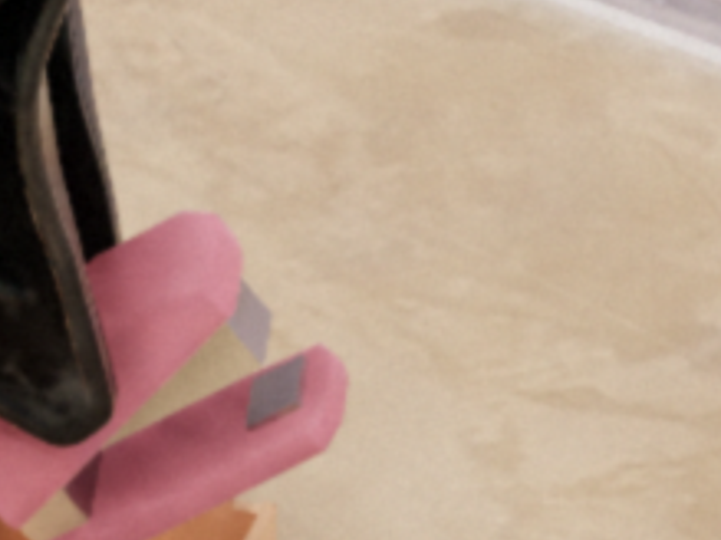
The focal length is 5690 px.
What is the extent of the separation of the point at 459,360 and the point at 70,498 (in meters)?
0.234

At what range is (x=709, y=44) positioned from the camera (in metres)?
1.246

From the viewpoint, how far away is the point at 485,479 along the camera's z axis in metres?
1.139

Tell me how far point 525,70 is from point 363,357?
101 mm

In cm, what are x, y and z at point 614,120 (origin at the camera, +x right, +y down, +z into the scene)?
(5.5, -3.2, 122.6)

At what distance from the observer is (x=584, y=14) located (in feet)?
4.117

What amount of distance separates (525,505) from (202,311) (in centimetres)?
23.0

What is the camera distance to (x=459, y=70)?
124.1cm

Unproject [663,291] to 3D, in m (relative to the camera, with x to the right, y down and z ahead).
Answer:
(0.063, 0.004, 1.182)

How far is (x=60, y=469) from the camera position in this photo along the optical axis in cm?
93.6

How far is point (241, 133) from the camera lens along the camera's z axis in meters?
1.225

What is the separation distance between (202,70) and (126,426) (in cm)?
31.4

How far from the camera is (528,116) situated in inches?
48.34

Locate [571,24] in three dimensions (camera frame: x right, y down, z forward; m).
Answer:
(0.046, -0.054, 1.252)

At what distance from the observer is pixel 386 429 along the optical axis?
1151mm

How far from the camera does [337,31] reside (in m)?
1.252
